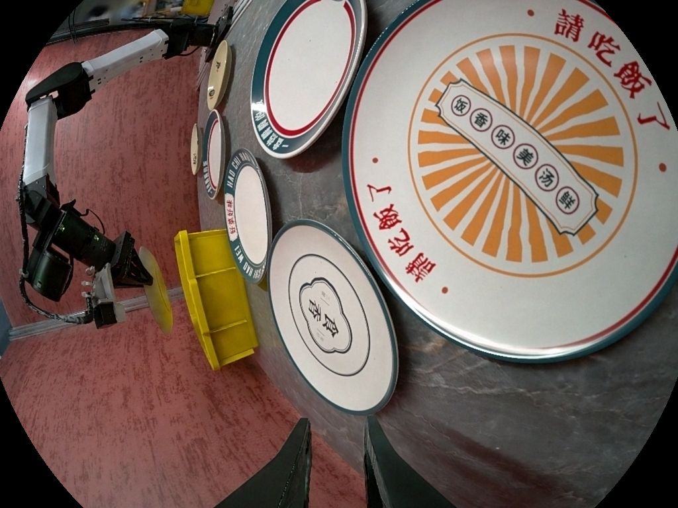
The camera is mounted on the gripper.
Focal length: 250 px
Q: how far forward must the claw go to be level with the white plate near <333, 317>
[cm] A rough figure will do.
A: 11
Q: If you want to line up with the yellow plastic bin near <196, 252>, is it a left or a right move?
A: left
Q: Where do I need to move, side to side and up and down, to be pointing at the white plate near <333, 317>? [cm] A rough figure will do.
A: 0 left; 1 up
